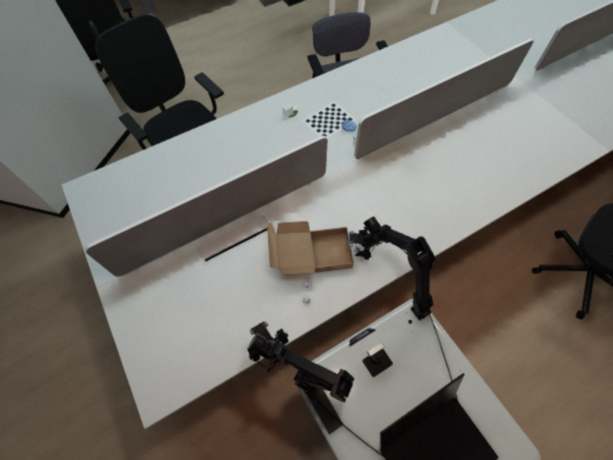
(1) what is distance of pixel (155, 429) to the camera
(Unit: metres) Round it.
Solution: around 2.2 m
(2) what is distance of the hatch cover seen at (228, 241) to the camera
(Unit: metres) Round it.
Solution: around 2.0 m
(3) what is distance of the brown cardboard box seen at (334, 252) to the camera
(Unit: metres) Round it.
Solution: around 1.9 m
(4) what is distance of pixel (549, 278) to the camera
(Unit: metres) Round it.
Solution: around 2.6 m
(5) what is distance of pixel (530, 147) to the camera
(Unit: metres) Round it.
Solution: around 2.3 m
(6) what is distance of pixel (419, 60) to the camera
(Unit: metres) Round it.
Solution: around 2.6 m
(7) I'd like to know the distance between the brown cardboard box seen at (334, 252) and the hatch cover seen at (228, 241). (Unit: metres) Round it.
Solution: around 0.5 m
